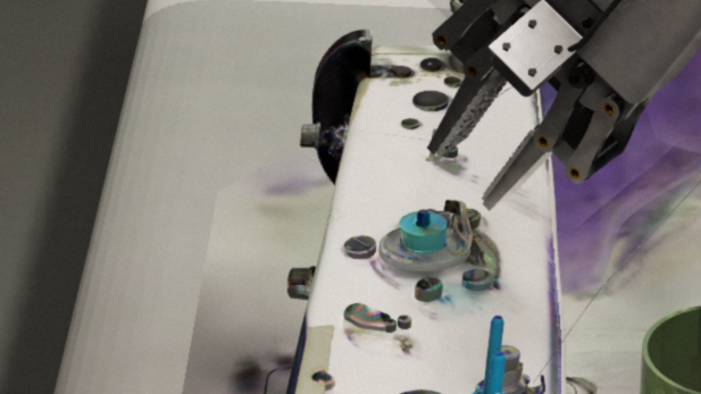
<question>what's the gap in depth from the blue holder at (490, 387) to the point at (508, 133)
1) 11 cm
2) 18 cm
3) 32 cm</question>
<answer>3</answer>
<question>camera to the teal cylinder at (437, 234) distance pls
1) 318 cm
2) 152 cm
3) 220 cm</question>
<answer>2</answer>
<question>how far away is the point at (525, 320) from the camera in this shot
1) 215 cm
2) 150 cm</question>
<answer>2</answer>
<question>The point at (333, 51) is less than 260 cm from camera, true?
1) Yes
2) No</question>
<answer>1</answer>
